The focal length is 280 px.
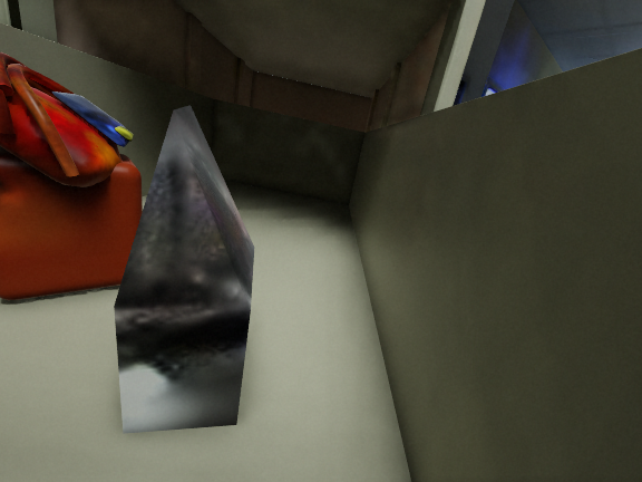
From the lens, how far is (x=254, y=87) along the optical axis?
875mm

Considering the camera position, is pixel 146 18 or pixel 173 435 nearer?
pixel 173 435

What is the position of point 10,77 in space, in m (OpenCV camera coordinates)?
(-0.148, -0.078, 0.140)

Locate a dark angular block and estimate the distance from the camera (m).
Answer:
(177, 296), 0.101 m

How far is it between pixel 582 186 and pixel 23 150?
226 mm

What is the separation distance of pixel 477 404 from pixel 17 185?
23.3cm

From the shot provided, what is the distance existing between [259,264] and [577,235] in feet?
0.81

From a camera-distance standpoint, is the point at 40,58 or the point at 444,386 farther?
the point at 40,58

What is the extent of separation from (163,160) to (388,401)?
16.4cm

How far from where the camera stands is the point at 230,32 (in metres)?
0.54

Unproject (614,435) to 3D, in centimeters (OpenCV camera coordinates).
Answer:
(5.3, 3.5, 4.8)

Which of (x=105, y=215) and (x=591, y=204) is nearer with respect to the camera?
(x=591, y=204)

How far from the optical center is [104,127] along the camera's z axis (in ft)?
0.57

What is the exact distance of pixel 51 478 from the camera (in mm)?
100

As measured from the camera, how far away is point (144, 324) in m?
0.10

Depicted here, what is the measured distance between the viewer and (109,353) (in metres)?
0.15

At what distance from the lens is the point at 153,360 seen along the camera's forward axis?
10.6 centimetres

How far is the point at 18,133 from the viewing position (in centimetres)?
14.1
